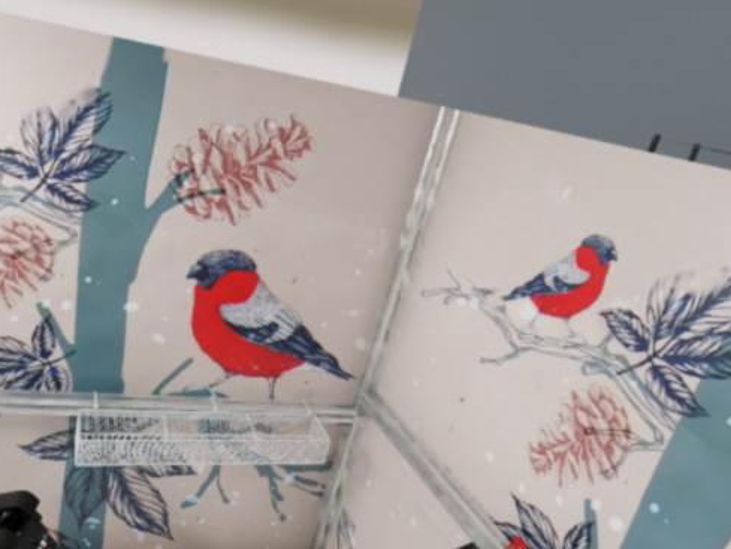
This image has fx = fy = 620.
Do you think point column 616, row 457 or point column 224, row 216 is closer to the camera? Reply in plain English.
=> That's point column 616, row 457.
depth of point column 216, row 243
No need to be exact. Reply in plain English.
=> Point column 216, row 243 sits about 0.99 m away.
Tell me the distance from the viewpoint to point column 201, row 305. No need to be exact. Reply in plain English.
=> Looks like 1.02 m.
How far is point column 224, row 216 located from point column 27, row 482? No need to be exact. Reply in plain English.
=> It's about 0.59 m.
